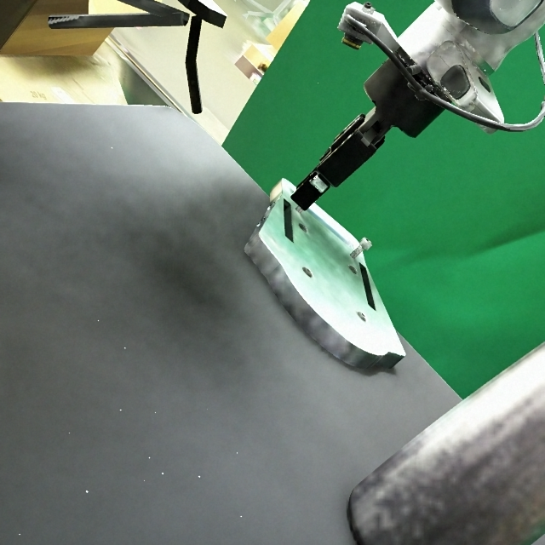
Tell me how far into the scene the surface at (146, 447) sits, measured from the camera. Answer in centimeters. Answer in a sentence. It's 44.8 centimetres away.
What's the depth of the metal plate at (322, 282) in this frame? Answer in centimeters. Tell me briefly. Approximately 78.3 centimetres.
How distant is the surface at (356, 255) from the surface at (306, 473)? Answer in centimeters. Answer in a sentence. It's about 39.9 centimetres.
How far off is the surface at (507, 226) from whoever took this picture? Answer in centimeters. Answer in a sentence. I'd estimate 101.2 centimetres.
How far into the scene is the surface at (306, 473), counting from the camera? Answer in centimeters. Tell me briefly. Somewhere near 55.1 centimetres.
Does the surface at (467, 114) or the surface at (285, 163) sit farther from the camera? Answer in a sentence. The surface at (285, 163) is the farther one.
